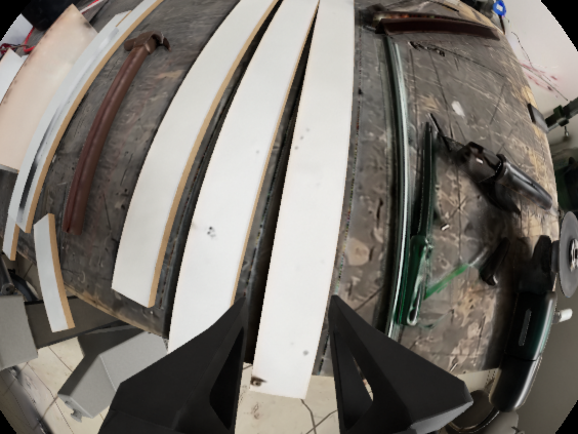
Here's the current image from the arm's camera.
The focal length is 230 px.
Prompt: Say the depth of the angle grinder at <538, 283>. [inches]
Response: 7.0 inches

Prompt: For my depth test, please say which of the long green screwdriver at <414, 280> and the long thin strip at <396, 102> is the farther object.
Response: the long thin strip

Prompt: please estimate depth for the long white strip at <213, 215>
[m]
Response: 0.234 meters

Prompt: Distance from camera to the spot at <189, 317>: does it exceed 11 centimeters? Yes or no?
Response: yes

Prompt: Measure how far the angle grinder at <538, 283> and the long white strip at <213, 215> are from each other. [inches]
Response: 17.0 inches

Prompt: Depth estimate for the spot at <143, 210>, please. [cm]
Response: 23.6 centimeters

